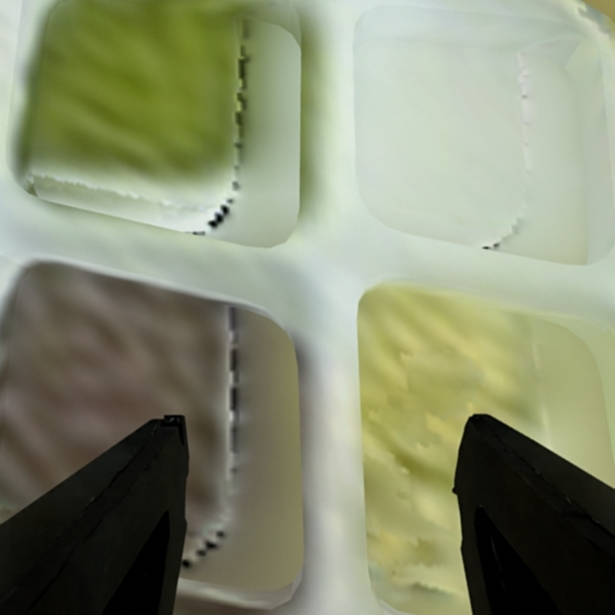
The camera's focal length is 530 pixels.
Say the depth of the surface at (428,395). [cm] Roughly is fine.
It's roughly 12 centimeters from the lens.
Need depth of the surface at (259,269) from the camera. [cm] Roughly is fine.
Roughly 12 centimeters from the viewpoint.
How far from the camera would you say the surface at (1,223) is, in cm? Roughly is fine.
That's 12 centimeters.
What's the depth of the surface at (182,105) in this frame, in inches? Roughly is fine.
Roughly 5 inches from the viewpoint.
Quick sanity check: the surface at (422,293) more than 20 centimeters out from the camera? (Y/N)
N
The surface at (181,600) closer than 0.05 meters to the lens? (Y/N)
N
